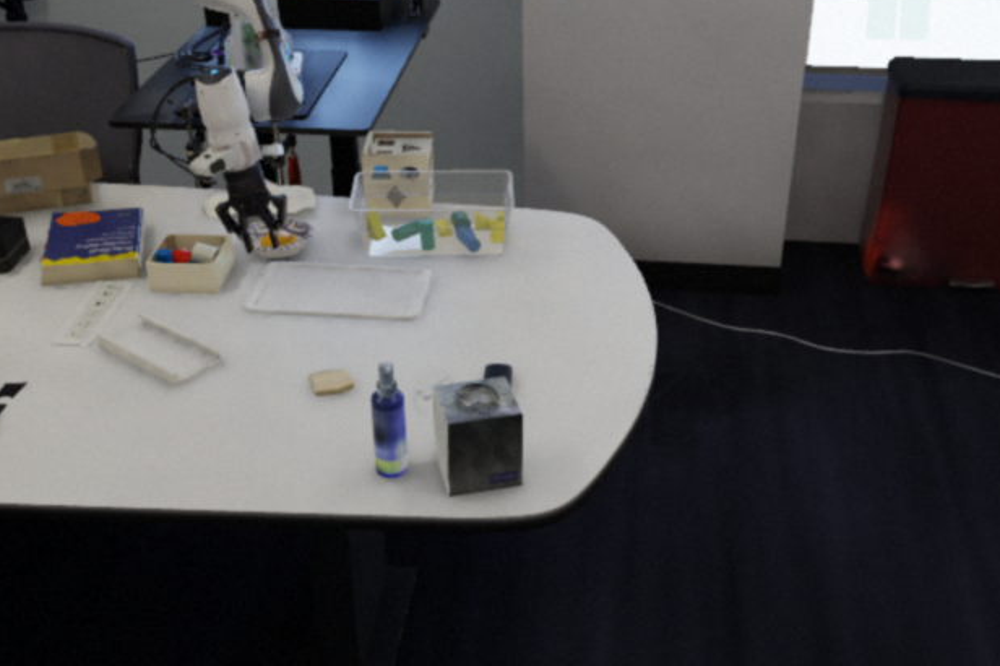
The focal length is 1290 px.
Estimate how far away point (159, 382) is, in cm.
221.2
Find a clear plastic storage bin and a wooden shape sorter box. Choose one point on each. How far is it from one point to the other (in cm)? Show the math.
Clear plastic storage bin: pixel (463, 228), depth ≈ 258.6 cm
Wooden shape sorter box: pixel (396, 151), depth ≈ 277.5 cm
Gap in the image plane ≈ 23.5 cm
Depth gap = 277.5 - 258.6 = 18.9 cm
Total distance = sqrt(gap in the image plane^2 + depth gap^2) = sqrt(23.5^2 + 18.9^2) = 30.2 cm
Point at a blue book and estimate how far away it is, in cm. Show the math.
Position in the image: (80, 244)
Edges: (45, 249), (142, 243)
Size in pixels = sqrt((142 - 45)^2 + (249 - 243)^2) = 97 px
Real size ≈ 18.5 cm
Distance = focal length * real size / size in pixels = 1290 * 18.5 / 97 = 246.0 cm
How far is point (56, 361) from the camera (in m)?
2.270
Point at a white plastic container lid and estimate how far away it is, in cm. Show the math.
Position in the image: (392, 283)
Edges: (253, 286), (428, 295)
Size in pixels = sqrt((428 - 253)^2 + (295 - 286)^2) = 175 px
Real size ≈ 34.3 cm
Distance = focal length * real size / size in pixels = 1290 * 34.3 / 175 = 252.8 cm
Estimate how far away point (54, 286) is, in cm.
251.1
